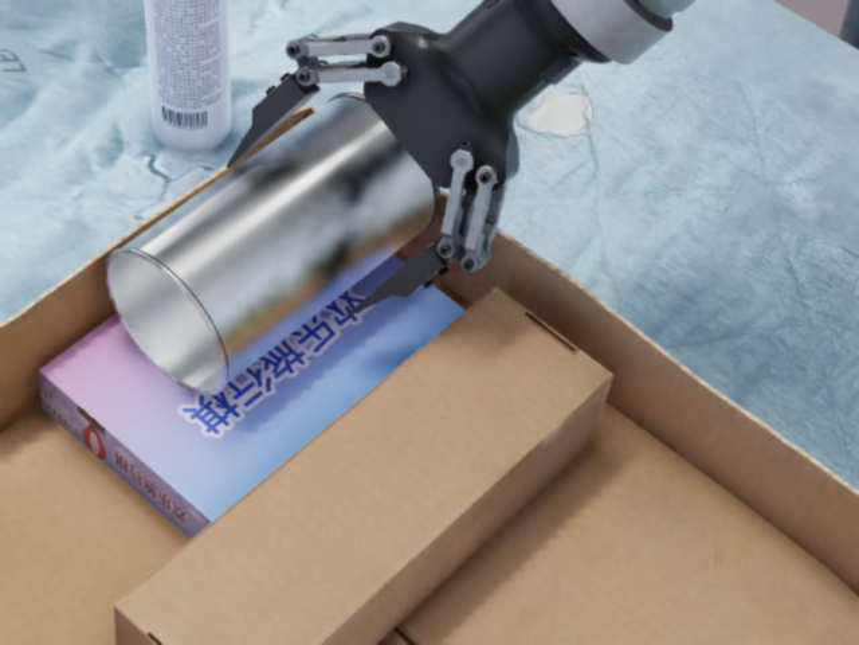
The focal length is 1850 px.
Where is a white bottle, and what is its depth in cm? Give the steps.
Location: (204, 42)
Edges: (149, 76), (229, 75)
Span in pixels = sqrt((229 - 149)**2 + (76 - 75)**2) = 80 px
Physical span ~ 4.4 cm
Distance from the camera = focal length * physical span / span in pixels = 1850 * 4.4 / 80 = 101.8 cm
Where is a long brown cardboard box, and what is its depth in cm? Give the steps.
Location: (332, 569)
Edges: (308, 442), (432, 591)
Span in pixels = sqrt((432 - 308)**2 + (591 - 442)**2) = 194 px
Physical span ~ 9.4 cm
Distance from the camera = focal length * physical span / span in pixels = 1850 * 9.4 / 194 = 89.6 cm
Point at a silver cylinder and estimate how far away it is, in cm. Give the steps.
Location: (234, 253)
Edges: (220, 178), (322, 309)
Span in pixels = sqrt((322 - 220)**2 + (309 - 178)**2) = 166 px
Physical span ~ 8.0 cm
Distance from the camera = focal length * physical span / span in pixels = 1850 * 8.0 / 166 = 89.2 cm
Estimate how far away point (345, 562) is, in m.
0.830
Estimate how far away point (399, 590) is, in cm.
84.7
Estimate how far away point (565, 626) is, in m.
0.892
